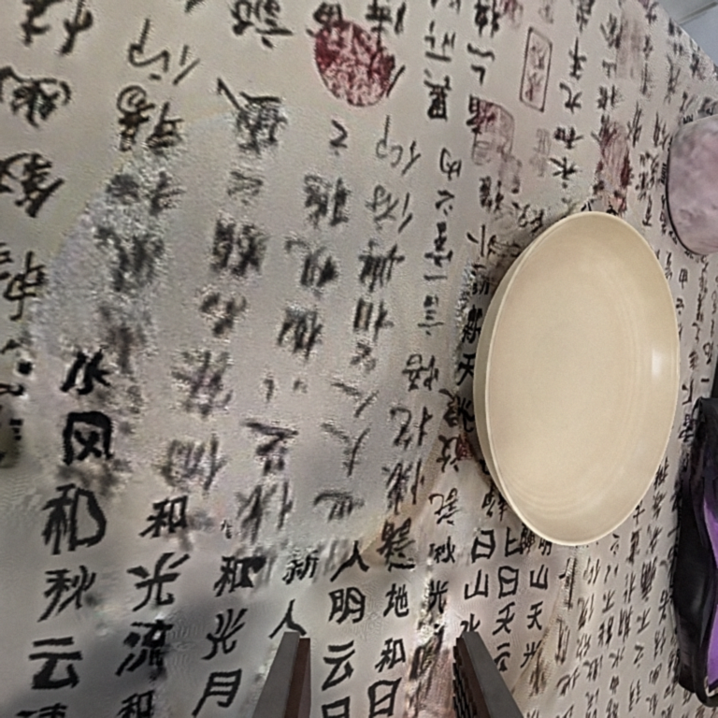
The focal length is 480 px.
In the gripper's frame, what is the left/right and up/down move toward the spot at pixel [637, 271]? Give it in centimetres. 17.8 right; 13.4 up
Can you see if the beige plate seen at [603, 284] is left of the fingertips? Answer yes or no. no
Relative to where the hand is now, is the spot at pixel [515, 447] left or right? right
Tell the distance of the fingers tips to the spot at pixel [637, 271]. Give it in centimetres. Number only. 29.5
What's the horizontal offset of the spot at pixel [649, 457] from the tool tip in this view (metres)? 0.193 right
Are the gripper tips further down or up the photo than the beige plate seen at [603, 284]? down
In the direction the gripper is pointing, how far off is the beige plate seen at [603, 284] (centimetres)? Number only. 19.4
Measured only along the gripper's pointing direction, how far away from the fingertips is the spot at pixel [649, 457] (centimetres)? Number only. 19.8
